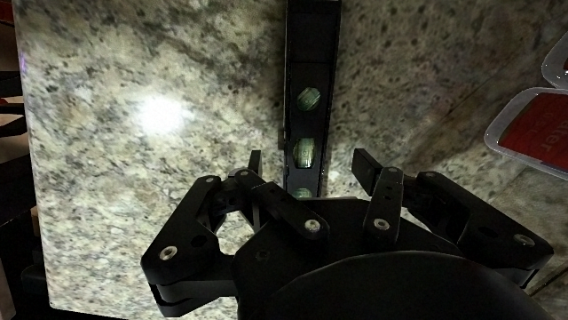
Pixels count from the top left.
Checking: how far is the surface at (139, 228) from the surface at (369, 74)?
A) 285 millimeters
B) 154 millimeters
A) 285 millimeters
Distance of the surface at (91, 37) from the lens?
A) 151 millimeters
B) 71 millimeters
A) 151 millimeters
What's the length of the vector from the surface at (272, 185) to the surface at (331, 34)?
A) 124 millimeters
B) 220 millimeters
A) 124 millimeters
I'm trying to tell which is farther from the camera, the surface at (56, 48) or the surface at (272, 185).
A) the surface at (56, 48)
B) the surface at (272, 185)
A) the surface at (56, 48)
what depth is the surface at (369, 74) at
A) 171 millimeters
B) 37 millimeters
C) 79 millimeters
D) 17 millimeters
A) 171 millimeters
Say whether the surface at (331, 34) sits closer to the lens than the surface at (139, 228) does.
A) No
B) Yes
B) Yes
How far is the surface at (550, 216) from the surface at (91, 37)?
A) 907 millimeters
B) 92 millimeters
C) 197 millimeters
D) 423 millimeters
D) 423 millimeters
Say the depth of the surface at (550, 216).
A) 470 millimeters
B) 121 millimeters
C) 299 millimeters
D) 191 millimeters
D) 191 millimeters
